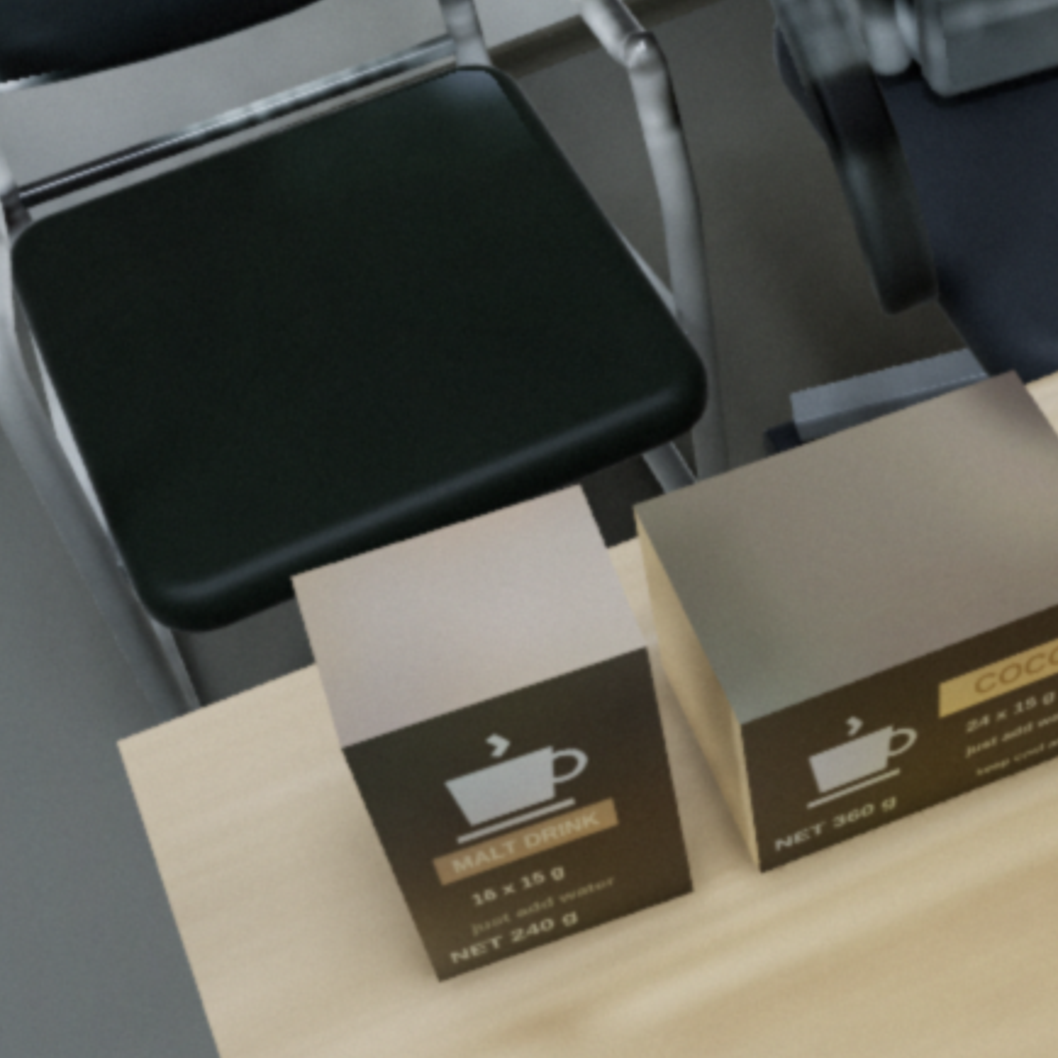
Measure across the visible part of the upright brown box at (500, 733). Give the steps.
Physical size ≈ 9.5 cm
Edge pixels: (356, 782), (653, 683)
Apparent size = √((653 - 356)² + (782 - 683)²) = 313 px
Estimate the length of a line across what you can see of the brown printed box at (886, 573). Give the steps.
Physical size ≈ 13.9 cm
Edge pixels: (832, 434), (972, 789)
Apparent size = √((972 - 832)² + (789 - 434)²) = 382 px
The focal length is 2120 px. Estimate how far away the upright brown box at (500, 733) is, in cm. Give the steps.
Depth = focal length × physical size / apparent size = 2120 × 9.5 / 313 = 64.3 cm
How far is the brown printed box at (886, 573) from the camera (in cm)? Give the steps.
Depth = focal length × physical size / apparent size = 2120 × 13.9 / 382 = 77.1 cm
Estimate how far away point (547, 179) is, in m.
1.610
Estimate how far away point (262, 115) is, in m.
1.686
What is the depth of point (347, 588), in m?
0.660
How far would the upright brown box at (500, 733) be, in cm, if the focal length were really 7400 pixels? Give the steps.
Depth = focal length × physical size / apparent size = 7400 × 9.5 / 313 = 224.6 cm
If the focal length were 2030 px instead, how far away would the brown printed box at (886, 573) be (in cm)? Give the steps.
Depth = focal length × physical size / apparent size = 2030 × 13.9 / 382 = 73.9 cm
